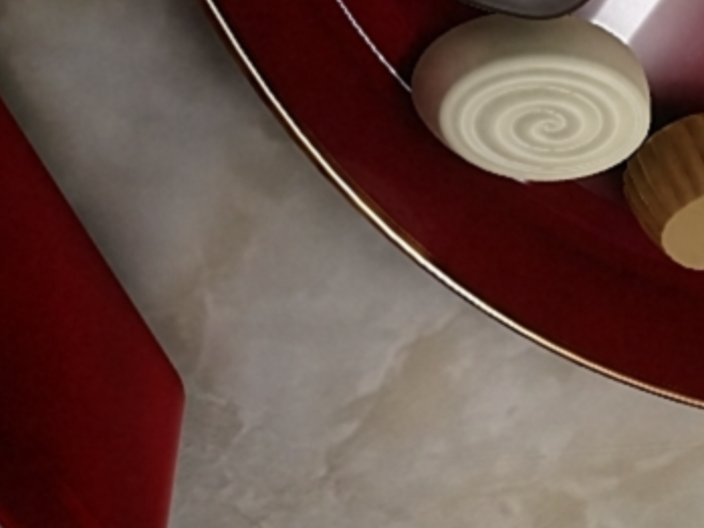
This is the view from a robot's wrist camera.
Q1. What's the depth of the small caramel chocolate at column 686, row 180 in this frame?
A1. Somewhere near 13.8 cm.

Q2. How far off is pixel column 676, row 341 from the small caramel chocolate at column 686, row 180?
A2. About 3.7 cm.

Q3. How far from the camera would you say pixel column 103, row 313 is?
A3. Around 15.7 cm.

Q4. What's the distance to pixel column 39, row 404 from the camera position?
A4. It's about 12.8 cm away.

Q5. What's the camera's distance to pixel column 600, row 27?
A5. It's about 13.9 cm away.

